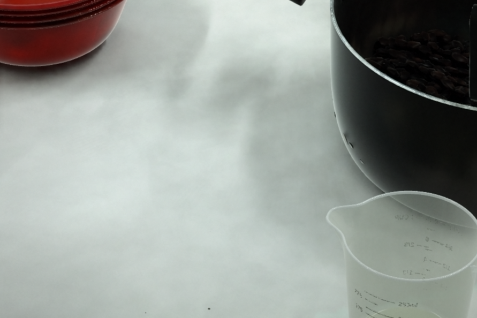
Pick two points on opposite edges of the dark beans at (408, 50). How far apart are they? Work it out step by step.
Real size ≈ 4.6 cm
Opposite edges: (376, 41), (437, 59)
Size in pixels = √((437 - 376)² + (59 - 41)²) = 64 px
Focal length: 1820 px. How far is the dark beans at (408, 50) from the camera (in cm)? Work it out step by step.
Distance from the camera = focal length × real size / size in pixels = 1820 × 4.6 / 64 = 130.8 cm
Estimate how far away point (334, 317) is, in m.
1.12
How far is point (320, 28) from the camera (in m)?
1.39
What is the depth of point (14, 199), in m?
1.21
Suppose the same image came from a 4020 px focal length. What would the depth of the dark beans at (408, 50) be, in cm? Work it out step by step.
Distance from the camera = focal length × real size / size in pixels = 4020 × 4.6 / 64 = 288.9 cm
